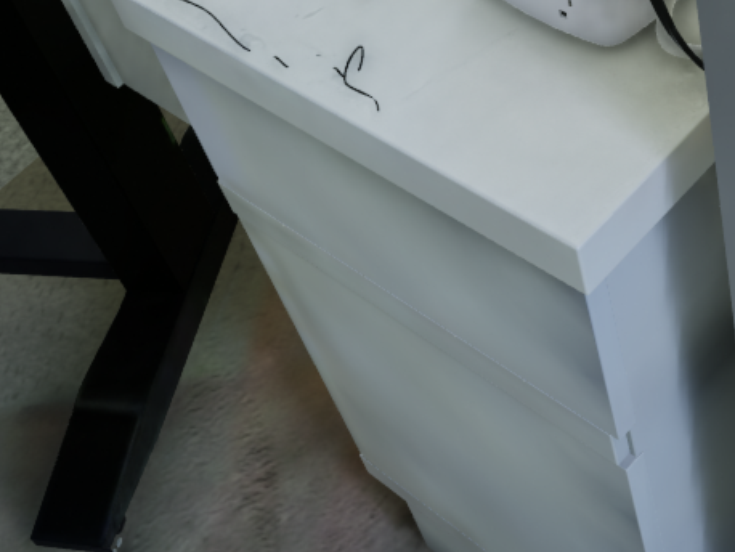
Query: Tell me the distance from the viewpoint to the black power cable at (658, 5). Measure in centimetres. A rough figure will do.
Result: 70 cm.
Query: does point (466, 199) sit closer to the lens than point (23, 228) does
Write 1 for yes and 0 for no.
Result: 1
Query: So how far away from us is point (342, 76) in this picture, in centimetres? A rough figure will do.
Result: 78 cm.
